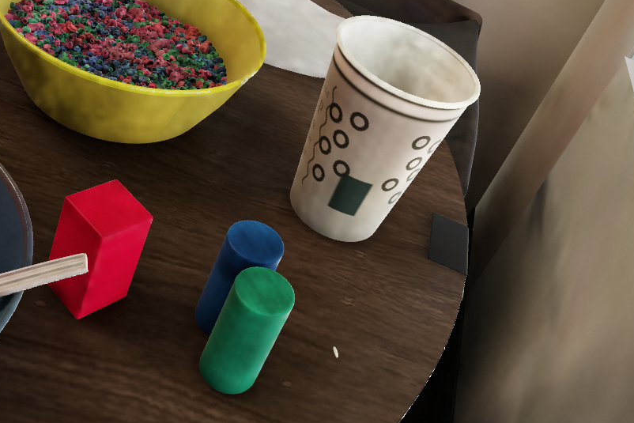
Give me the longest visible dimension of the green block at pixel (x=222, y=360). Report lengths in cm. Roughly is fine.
6 cm.
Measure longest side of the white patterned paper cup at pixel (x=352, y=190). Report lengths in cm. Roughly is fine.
14 cm.
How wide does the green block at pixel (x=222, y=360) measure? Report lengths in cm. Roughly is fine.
3 cm.
